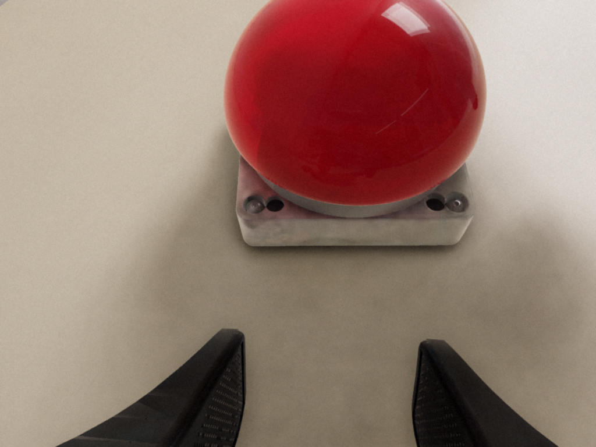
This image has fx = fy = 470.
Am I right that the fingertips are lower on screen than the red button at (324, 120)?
Yes.
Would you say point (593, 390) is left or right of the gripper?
Going by the photo, right.
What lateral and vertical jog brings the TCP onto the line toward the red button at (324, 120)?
Needs 0.3 cm to the left and 5.7 cm up to point at the red button at (324, 120).
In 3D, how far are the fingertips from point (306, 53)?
approx 8.5 cm
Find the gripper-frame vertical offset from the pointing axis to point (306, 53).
The gripper's vertical error to point (306, 53), expressed in its own frame, is 7.5 cm up.
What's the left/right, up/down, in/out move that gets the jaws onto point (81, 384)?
The fingertips need to go 8.4 cm to the left, 3.1 cm down and 2.7 cm forward.
